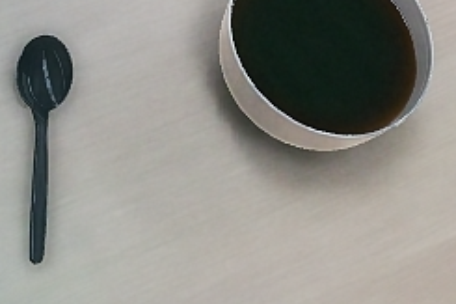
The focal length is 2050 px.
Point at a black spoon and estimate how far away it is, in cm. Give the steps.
Location: (45, 77)
Edge pixels: (43, 35), (43, 255)
Apparent size = 255 - 35 = 220 px
Physical size ≈ 11.5 cm
Depth = focal length * physical size / apparent size = 2050 * 11.5 / 220 = 107.2 cm
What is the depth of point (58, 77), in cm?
105.6
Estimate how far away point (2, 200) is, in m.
1.018
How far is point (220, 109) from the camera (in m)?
1.093
